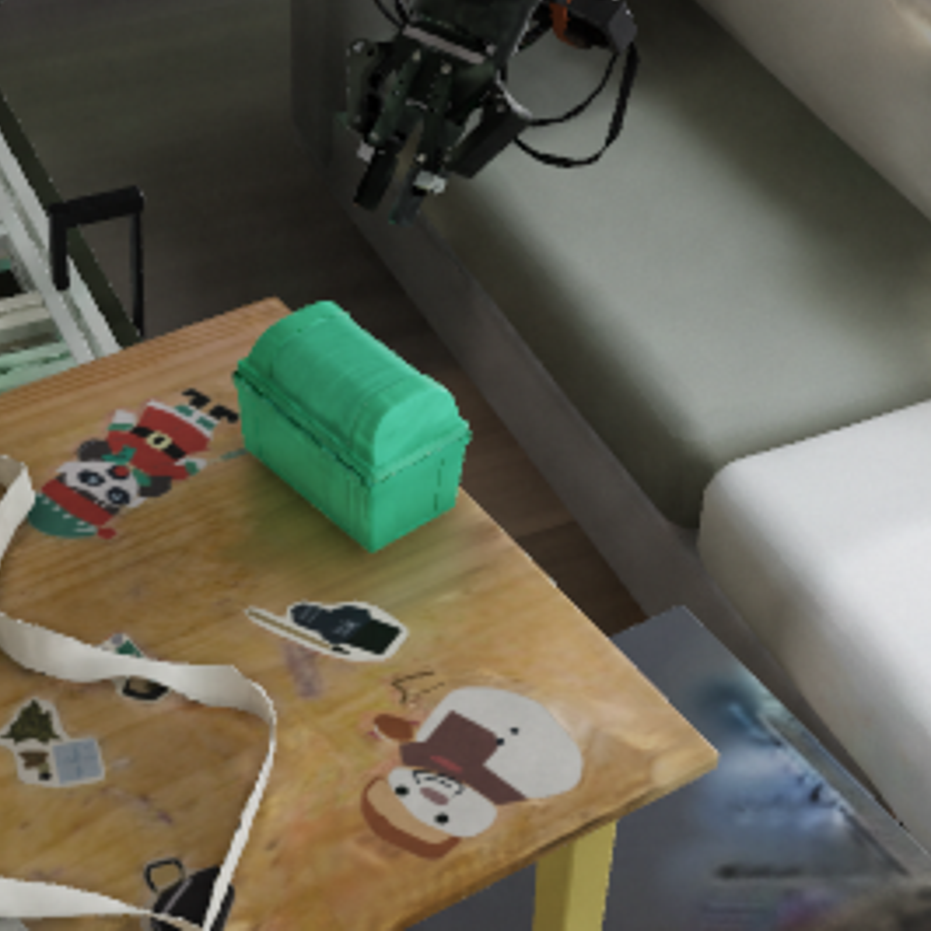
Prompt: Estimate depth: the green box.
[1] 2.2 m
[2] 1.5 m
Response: [2]

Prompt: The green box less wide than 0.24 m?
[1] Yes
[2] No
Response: [1]

